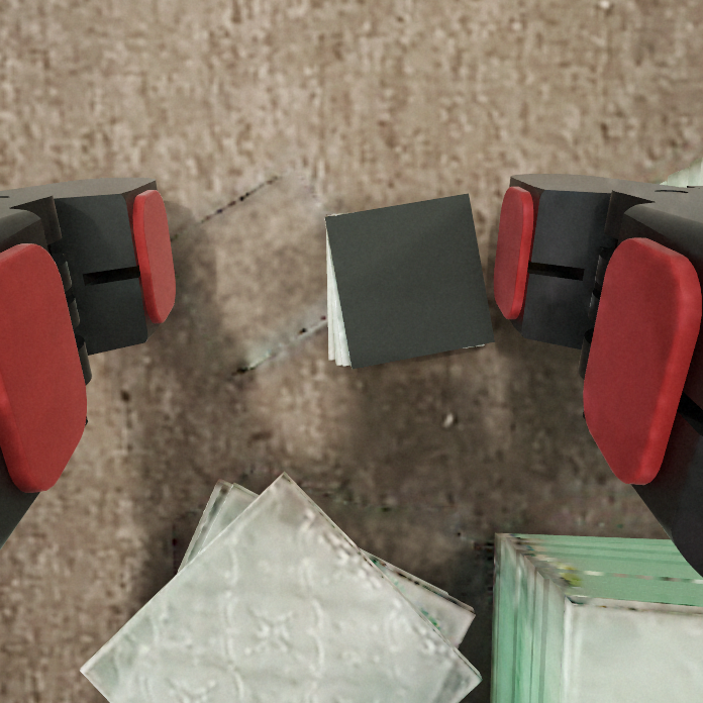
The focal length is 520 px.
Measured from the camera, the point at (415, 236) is 6.4 inches away.
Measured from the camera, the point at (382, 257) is 6.4 inches away.
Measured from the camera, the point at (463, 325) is 6.5 inches away.
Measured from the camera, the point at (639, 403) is 2.9 inches away.
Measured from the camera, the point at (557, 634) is 5.5 inches away.
